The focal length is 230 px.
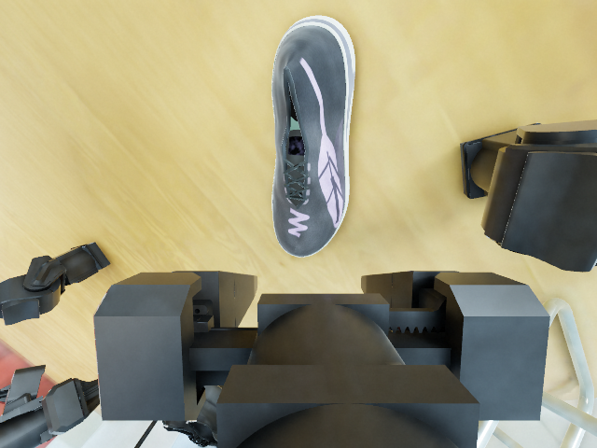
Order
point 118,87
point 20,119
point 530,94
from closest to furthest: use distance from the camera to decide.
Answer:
point 530,94, point 118,87, point 20,119

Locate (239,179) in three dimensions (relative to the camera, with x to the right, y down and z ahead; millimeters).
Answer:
(-93, -69, 353)

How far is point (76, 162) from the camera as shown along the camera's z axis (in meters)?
0.43

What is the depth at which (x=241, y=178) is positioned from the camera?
1.152ft

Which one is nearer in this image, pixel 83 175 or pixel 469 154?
pixel 469 154

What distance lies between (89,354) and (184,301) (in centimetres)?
109.9

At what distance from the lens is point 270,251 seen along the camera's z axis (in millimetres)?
396

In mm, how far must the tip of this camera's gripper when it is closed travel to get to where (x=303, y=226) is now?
120

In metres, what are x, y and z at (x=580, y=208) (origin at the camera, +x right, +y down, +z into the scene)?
(0.149, -0.008, 0.119)

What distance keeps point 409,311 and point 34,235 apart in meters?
0.86

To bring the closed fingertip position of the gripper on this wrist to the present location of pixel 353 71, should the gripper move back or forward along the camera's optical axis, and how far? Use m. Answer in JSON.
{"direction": "forward", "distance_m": 0.052}

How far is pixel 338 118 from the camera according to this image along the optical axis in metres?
0.24

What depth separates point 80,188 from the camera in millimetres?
456

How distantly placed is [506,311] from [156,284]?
14.2cm

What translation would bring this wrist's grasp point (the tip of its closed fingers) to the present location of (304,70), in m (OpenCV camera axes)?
(-0.004, -0.178, 0.003)

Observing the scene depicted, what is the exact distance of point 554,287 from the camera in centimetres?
29.6

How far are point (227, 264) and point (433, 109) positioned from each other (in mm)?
401

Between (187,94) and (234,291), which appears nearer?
(234,291)

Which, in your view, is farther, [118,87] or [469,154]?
[118,87]

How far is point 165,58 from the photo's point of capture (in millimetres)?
305

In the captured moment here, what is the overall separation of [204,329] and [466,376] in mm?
112

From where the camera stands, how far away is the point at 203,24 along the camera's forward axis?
0.28 m

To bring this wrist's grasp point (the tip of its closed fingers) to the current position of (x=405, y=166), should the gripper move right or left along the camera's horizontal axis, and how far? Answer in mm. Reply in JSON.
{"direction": "right", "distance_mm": 125}

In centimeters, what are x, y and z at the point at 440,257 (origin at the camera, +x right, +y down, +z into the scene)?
(20.2, 4.7, 32.0)

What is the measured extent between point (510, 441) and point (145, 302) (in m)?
0.52

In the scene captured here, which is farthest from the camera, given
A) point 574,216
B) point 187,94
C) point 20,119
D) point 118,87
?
point 20,119

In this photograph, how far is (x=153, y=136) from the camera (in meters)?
0.36
